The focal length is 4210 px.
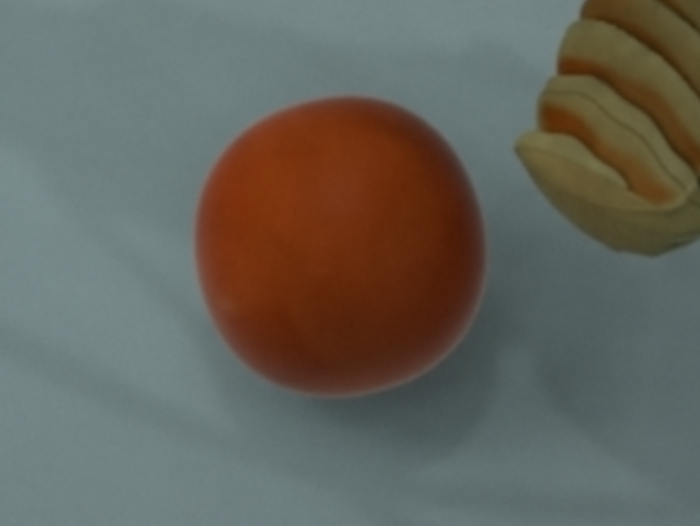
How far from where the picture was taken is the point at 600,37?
1.020m

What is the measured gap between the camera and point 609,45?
1018 mm

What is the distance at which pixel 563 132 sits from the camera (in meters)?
1.025

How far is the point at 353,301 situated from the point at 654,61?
0.097 m

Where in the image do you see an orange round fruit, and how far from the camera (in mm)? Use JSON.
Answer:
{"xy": [318, 195], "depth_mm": 1039}

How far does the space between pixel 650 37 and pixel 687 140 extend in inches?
1.07

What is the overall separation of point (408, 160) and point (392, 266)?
2.8 cm

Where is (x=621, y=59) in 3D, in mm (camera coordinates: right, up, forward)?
(65, 49, 1015)

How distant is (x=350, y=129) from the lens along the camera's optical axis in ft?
3.445

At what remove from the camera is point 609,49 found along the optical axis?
3.340ft

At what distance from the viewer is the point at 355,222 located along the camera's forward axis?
1.037m

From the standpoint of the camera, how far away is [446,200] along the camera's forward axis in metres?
1.049

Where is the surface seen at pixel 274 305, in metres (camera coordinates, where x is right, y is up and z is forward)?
(-0.019, -0.011, 1.043)

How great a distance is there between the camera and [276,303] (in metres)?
1.043

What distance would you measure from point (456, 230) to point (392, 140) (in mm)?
27
